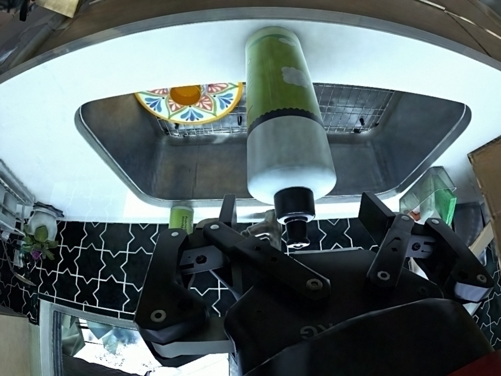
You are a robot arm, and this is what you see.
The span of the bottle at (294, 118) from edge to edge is 6 cm.
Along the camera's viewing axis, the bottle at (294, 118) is 15 cm out.
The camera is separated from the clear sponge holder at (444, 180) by 45 cm.
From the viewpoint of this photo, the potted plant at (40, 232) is 58 cm away.
